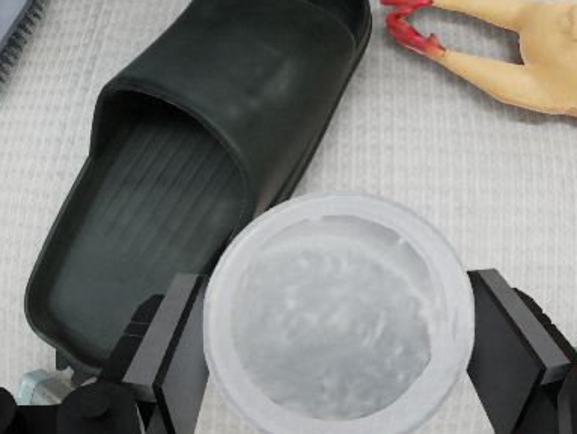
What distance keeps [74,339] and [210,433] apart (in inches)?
3.60

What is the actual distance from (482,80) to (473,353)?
7.04 inches

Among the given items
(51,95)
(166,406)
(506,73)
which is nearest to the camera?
(166,406)

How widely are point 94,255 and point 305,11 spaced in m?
0.17

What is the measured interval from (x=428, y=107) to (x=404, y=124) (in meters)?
0.02

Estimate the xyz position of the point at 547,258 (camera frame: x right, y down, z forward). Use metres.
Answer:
(0.157, 0.030, 0.216)

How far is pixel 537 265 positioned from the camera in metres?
0.22

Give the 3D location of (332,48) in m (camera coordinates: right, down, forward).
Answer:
(0.021, -0.082, 0.187)

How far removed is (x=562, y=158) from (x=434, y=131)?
93mm

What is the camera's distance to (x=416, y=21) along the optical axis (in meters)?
0.24

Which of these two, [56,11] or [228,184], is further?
[56,11]

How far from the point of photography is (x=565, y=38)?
0.576ft

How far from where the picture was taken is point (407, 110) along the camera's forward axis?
0.756 feet

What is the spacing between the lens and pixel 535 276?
215 mm

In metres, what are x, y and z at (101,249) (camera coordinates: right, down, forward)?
(-0.102, 0.020, 0.210)

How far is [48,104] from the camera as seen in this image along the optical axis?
241 millimetres

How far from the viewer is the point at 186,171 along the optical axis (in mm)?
215

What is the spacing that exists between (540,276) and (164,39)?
0.25 meters

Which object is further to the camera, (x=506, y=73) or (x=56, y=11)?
(x=56, y=11)

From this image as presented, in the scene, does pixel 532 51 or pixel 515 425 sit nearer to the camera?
pixel 515 425

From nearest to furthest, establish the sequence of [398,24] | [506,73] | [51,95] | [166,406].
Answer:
[166,406] < [506,73] < [398,24] < [51,95]

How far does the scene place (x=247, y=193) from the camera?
169 millimetres

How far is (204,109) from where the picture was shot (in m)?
0.15
